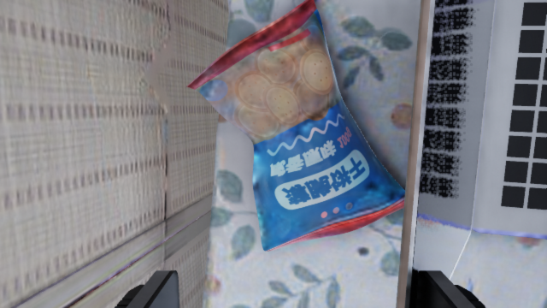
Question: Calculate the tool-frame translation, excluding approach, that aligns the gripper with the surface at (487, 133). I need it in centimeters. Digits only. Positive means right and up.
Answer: 14.7, 4.8

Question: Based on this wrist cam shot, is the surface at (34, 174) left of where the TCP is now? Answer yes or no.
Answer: yes

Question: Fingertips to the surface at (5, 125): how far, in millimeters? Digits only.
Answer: 271

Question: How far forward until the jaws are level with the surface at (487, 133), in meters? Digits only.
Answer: 0.163

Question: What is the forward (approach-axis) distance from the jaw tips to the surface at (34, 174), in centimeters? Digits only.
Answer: 17.5

